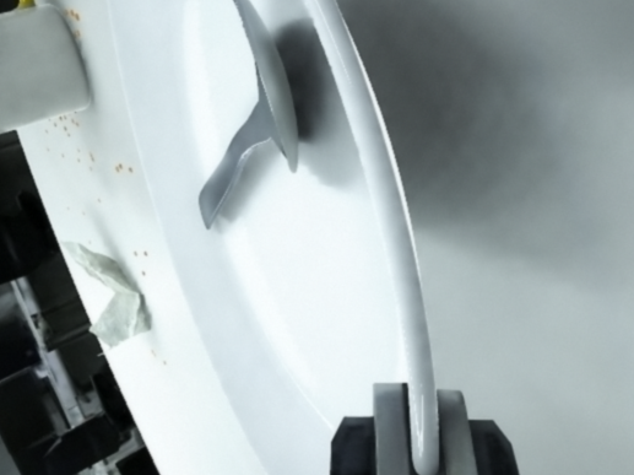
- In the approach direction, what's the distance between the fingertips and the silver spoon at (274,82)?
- 2.4 cm
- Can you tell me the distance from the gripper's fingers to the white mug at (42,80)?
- 43.2 cm
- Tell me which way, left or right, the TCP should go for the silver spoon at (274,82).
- left
